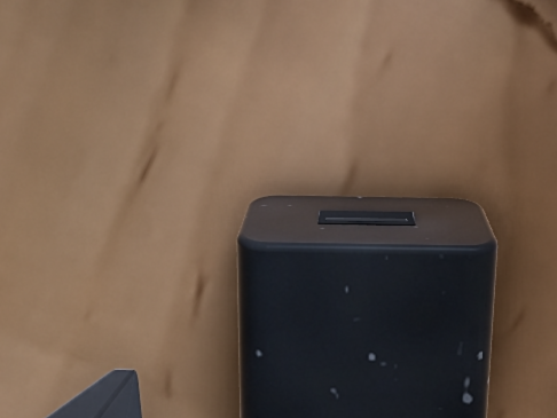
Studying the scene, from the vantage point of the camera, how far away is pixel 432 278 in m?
0.109

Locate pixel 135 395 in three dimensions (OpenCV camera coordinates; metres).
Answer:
(-0.017, 0.023, 0.112)

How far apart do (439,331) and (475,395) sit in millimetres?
10

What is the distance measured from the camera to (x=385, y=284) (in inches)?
4.32

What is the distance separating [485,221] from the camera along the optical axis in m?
0.116

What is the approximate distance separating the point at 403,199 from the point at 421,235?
14 millimetres

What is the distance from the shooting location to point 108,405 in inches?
3.92

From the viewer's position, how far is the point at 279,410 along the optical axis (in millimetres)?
116

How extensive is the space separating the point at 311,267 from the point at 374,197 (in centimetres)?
2.1

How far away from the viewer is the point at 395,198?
12.6 cm

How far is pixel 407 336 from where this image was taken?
0.366 feet

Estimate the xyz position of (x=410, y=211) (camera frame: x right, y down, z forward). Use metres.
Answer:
(0.018, 0.000, 0.121)

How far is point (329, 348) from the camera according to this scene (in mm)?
113

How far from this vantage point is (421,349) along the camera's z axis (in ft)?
0.368

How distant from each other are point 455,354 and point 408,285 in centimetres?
1.1

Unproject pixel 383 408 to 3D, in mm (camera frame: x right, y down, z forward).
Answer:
(13, 25, 115)
